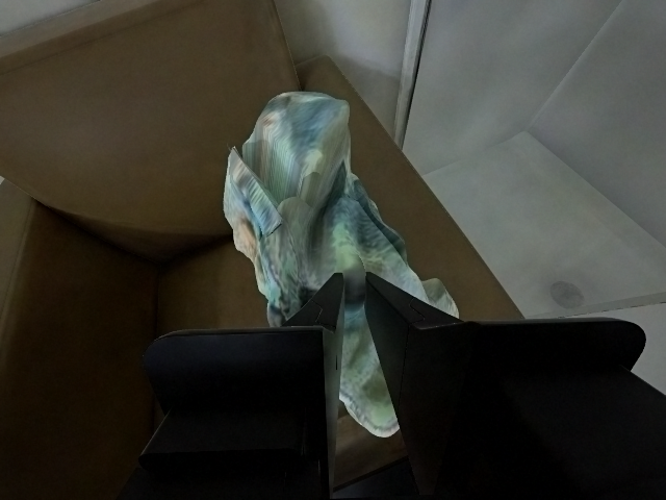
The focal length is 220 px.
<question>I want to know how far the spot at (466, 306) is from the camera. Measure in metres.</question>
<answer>0.253 metres</answer>
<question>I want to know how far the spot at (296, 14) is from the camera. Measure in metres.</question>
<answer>0.474 metres</answer>
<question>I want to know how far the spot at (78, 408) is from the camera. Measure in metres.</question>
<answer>0.363 metres</answer>
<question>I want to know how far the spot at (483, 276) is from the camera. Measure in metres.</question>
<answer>0.263 metres</answer>
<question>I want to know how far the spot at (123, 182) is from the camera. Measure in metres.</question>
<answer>0.428 metres</answer>
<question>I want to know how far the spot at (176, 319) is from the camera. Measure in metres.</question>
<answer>0.547 metres</answer>
